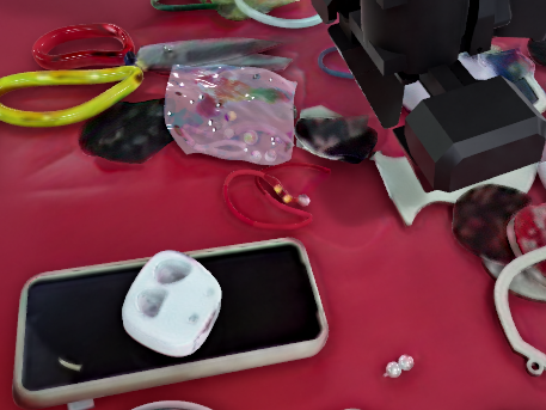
1. Which sits closer to the camera, the scissors at (x=208, y=56) or the white block at (x=153, y=304), in this frame?
The white block.
2. Looking at this photo, what's the depth of the point at (x=446, y=234)?
43.9 cm.
3. Can you measure the scissors at (x=208, y=56) to the point at (x=154, y=12)?
9.5 cm.
4. Depth reading at the point at (x=284, y=20)?
60.1 cm.
